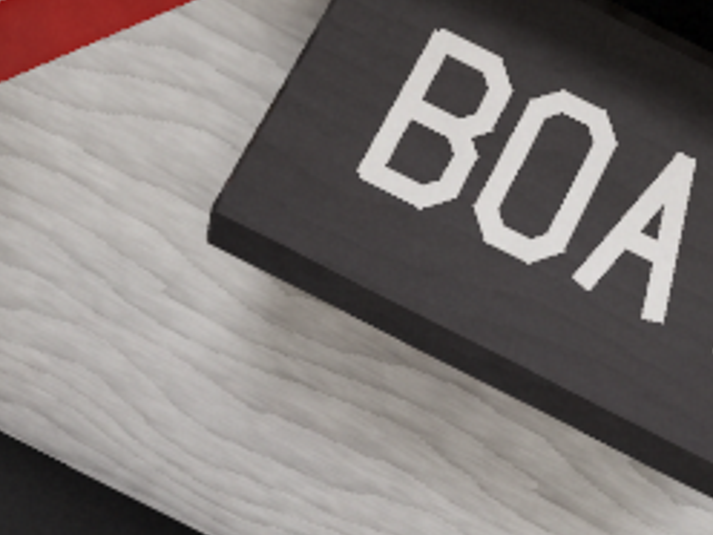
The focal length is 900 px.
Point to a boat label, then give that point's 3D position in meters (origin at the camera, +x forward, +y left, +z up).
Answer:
(406, 130), at (0.089, -0.005, 0.013)

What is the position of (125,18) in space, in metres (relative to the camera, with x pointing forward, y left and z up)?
(0.121, 0.028, 0.031)

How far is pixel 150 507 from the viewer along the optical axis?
0.177 m

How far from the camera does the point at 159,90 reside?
125 millimetres

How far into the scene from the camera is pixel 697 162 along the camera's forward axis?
84mm

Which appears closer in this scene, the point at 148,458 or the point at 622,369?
the point at 622,369

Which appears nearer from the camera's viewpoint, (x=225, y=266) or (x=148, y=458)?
(x=225, y=266)

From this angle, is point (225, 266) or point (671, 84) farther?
point (225, 266)

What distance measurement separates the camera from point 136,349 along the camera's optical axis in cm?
15.5

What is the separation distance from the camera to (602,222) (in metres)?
0.085

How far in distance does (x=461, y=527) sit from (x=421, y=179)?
78mm

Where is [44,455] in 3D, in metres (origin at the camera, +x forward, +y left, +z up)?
(0.181, 0.055, -0.034)

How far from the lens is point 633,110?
0.281ft

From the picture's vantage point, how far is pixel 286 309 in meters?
0.136

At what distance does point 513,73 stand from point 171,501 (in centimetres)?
11.6

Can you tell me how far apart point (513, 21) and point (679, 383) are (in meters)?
0.039

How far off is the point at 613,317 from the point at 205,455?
0.318 feet

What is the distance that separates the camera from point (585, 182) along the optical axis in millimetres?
85
